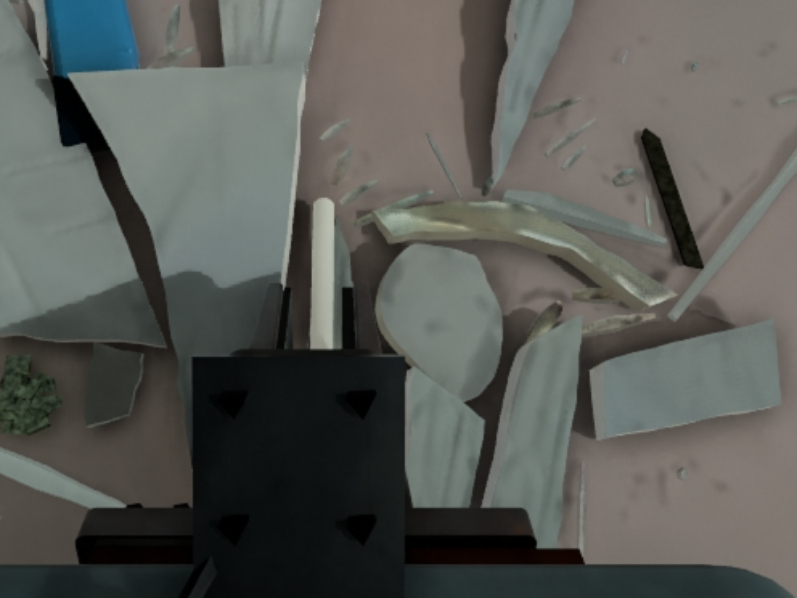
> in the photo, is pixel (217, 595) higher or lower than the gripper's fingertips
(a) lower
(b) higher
(a)
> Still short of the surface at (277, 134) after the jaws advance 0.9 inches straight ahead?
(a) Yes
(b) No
(a)
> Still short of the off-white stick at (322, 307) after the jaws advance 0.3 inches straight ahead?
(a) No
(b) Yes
(b)
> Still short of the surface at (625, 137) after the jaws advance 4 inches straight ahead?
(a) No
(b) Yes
(a)
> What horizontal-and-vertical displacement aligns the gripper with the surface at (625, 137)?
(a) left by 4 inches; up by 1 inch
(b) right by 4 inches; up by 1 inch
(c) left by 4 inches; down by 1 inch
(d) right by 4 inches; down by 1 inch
(b)
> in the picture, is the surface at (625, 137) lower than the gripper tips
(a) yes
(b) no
(b)
